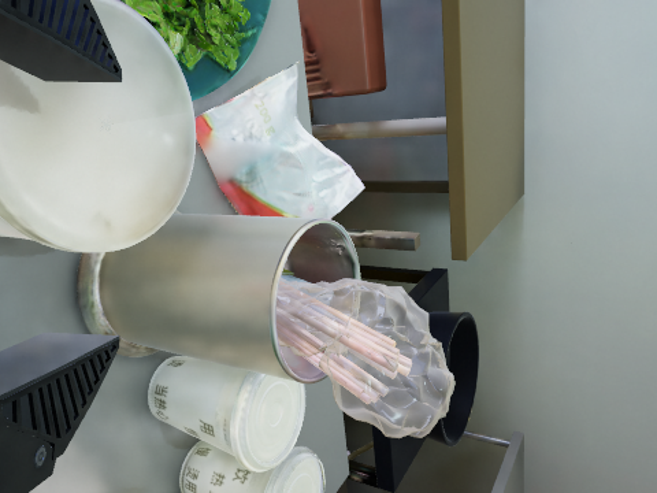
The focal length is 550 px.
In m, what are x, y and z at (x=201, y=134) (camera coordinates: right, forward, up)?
(-0.105, 0.451, 0.092)

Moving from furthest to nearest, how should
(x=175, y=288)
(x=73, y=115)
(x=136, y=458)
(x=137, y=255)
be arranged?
(x=136, y=458) → (x=137, y=255) → (x=175, y=288) → (x=73, y=115)

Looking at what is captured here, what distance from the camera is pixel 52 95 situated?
0.232m

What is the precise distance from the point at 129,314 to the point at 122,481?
0.145 metres

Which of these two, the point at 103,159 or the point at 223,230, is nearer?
the point at 103,159

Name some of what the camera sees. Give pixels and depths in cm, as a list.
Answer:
- pink straws [382,389]: 28.7 cm

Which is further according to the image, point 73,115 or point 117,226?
point 117,226

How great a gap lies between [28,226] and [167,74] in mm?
108

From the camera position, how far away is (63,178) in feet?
0.783

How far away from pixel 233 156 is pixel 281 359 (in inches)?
8.89

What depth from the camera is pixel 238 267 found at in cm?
30.7

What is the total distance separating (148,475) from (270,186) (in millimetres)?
259

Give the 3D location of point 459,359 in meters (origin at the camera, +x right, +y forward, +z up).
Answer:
(0.399, 1.698, -0.346)

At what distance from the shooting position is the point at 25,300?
33.4 cm

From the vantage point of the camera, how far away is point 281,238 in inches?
12.09

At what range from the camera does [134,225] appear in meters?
0.274

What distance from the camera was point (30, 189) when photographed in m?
0.225

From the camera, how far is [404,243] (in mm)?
1269
